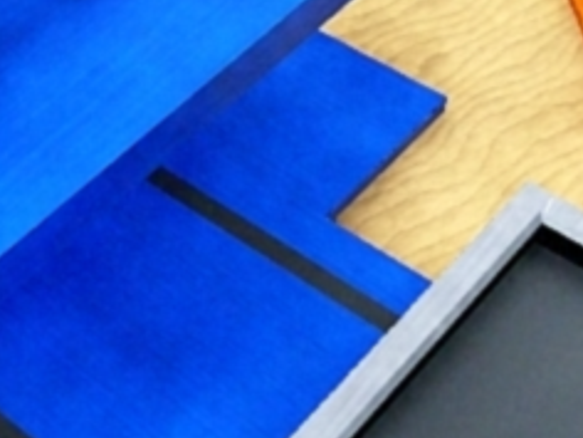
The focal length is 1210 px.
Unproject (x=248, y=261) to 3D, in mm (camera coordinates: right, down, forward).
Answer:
(-13, 13, 370)

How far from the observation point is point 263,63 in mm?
268

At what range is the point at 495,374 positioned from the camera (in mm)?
311

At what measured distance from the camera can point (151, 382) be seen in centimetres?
33.8

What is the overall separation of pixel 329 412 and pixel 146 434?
0.209 ft

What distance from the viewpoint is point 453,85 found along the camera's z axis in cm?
43.7

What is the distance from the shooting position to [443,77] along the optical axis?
43.9 centimetres

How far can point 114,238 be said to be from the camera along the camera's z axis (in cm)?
37.1

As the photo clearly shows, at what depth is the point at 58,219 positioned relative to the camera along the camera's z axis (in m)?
0.228

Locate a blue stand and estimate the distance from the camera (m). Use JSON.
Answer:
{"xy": [3, 169], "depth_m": 0.232}

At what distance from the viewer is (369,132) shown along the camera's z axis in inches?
16.08

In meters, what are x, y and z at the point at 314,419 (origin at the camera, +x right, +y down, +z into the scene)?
(0.005, 0.047, 0.286)
